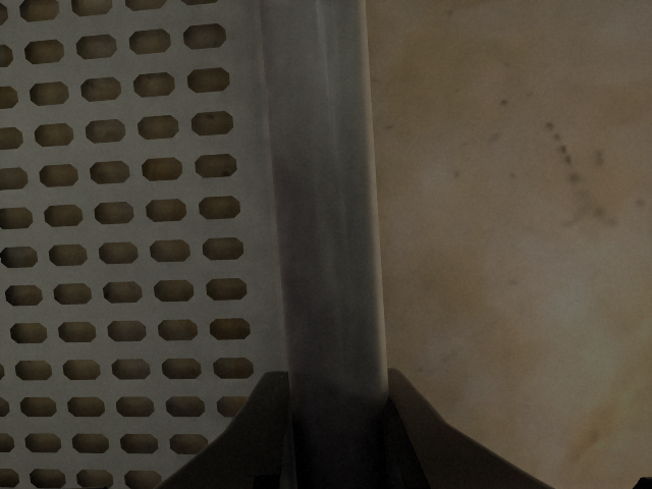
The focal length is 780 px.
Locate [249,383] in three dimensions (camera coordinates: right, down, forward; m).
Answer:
(-0.022, 0.040, 0.224)

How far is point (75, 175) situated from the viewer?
22.9cm

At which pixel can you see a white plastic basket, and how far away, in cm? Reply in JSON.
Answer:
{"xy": [344, 392], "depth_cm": 11.1}

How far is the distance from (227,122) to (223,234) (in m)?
0.032

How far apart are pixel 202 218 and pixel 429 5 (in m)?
0.084

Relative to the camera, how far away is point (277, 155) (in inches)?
4.26

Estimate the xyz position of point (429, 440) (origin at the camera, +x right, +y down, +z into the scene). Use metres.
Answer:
(0.013, 0.025, 0.099)

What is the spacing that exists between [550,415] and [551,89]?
89mm

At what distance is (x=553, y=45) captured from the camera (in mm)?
200

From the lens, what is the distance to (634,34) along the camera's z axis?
0.196 metres

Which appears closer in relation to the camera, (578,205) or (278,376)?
(278,376)

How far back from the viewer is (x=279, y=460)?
0.095 metres

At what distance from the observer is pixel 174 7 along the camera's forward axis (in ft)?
0.691

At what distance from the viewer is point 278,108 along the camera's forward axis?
0.350ft

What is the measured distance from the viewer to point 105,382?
0.232 metres

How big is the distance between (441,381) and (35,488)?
131mm

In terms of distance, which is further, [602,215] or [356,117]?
[602,215]

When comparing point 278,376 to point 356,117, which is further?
point 278,376
